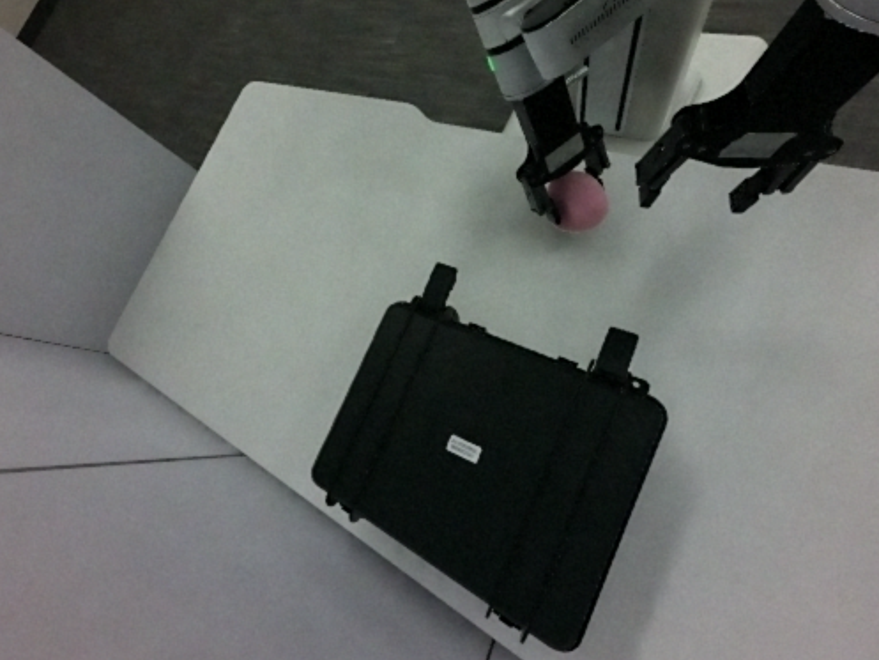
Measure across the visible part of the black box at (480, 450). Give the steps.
Physical size ≈ 26.3 cm
Edges: (345, 397), (632, 510)
Apparent size = √((632 − 345)² + (510 − 397)²) = 308 px
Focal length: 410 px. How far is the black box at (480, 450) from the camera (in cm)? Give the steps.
Distance = focal length × physical size ÷ apparent size = 410 × 26.3 ÷ 308 = 35.0 cm
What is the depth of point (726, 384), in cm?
41.1
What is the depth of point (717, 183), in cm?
46.1
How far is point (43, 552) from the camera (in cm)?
28.9
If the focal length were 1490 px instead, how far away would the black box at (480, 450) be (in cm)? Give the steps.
Distance = focal length × physical size ÷ apparent size = 1490 × 26.3 ÷ 308 = 127.2 cm
